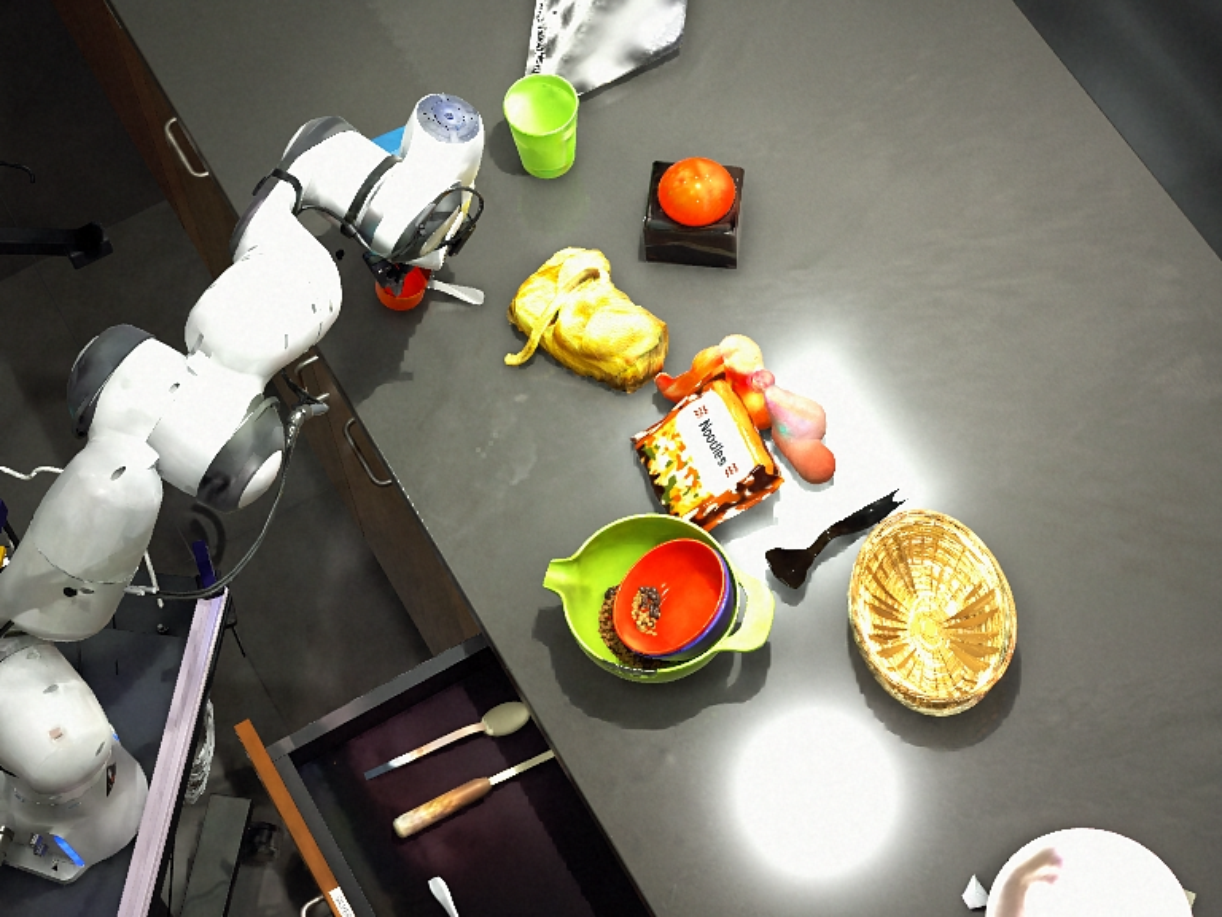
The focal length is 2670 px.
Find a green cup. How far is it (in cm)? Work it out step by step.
Pixel: (525, 102)
Endpoints: (540, 73), (540, 177)
Size in pixels = 177 - 73 = 104 px
Actual size ≈ 12.8 cm
Distance from the camera = focal length · actual size / size in pixels = 2670 · 12.8 / 104 = 328.6 cm
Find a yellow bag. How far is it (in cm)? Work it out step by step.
Pixel: (621, 358)
Endpoints: (513, 298), (668, 334)
Size in pixels = √((668 - 513)² + (334 - 298)²) = 159 px
Actual size ≈ 18.8 cm
Distance from the camera = focal length · actual size / size in pixels = 2670 · 18.8 / 159 = 315.7 cm
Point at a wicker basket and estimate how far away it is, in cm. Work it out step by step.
Pixel: (925, 636)
Endpoints: (860, 642), (1002, 572)
Size in pixels = √((1002 - 860)² + (642 - 572)²) = 158 px
Actual size ≈ 17.5 cm
Distance from the camera = focal length · actual size / size in pixels = 2670 · 17.5 / 158 = 295.7 cm
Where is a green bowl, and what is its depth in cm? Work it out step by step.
Pixel: (589, 585)
Endpoints: (580, 648), (729, 558)
Size in pixels = √((729 - 580)² + (648 - 558)²) = 174 px
Actual size ≈ 19.2 cm
Distance from the camera = focal length · actual size / size in pixels = 2670 · 19.2 / 174 = 294.6 cm
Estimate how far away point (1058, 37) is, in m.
4.38
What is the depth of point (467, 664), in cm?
302.3
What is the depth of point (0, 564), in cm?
304.5
